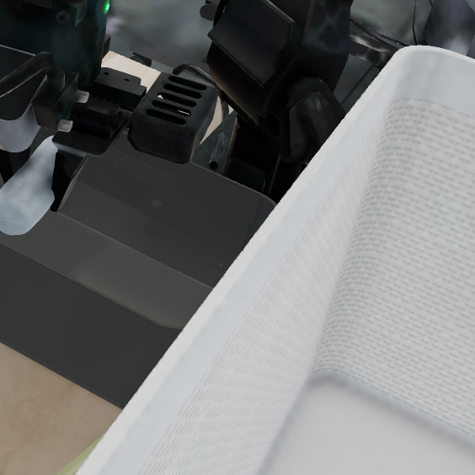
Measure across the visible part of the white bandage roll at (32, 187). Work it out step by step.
Actual size ≈ 2.8 cm
Edges: (15, 172), (51, 205)
Size in the image = √((51 - 15)² + (205 - 172)²) = 49 px
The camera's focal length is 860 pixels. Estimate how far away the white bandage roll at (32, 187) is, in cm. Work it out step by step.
Depth = focal length × actual size / size in the image = 860 × 2.8 / 49 = 49.1 cm
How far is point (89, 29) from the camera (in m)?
0.42
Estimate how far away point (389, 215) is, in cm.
45.9
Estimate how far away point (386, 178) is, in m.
0.45
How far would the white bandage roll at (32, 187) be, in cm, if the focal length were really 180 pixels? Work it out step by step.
Depth = focal length × actual size / size in the image = 180 × 2.8 / 49 = 10.3 cm
